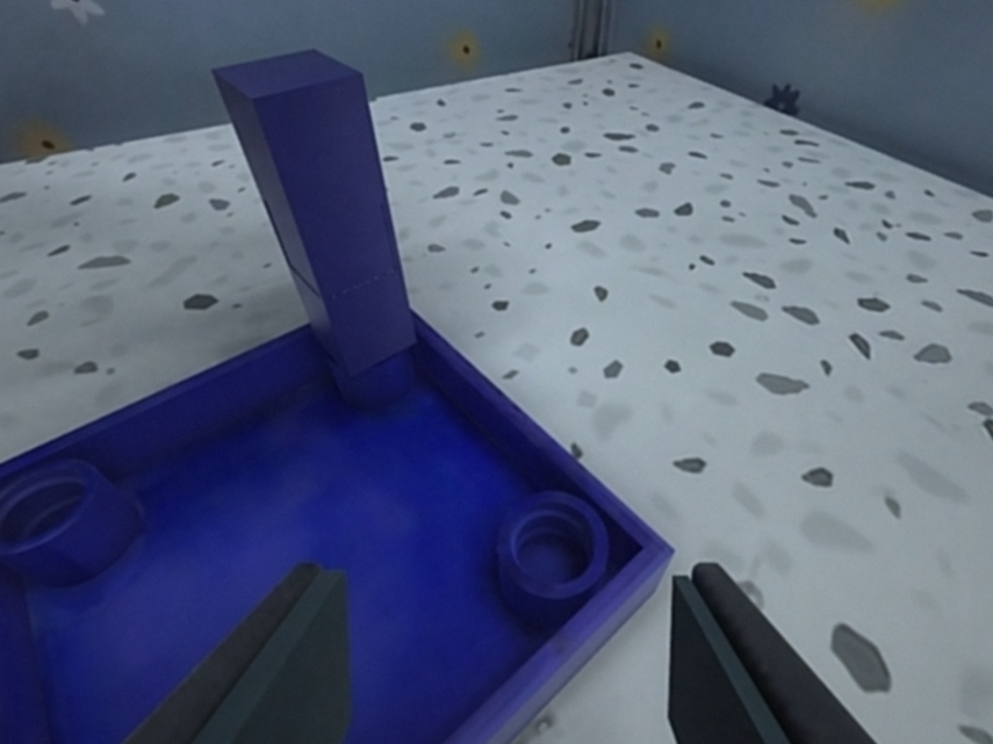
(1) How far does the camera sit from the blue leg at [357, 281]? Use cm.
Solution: The blue leg at [357, 281] sits about 17 centimetres away.
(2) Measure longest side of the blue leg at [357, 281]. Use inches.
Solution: around 4 inches
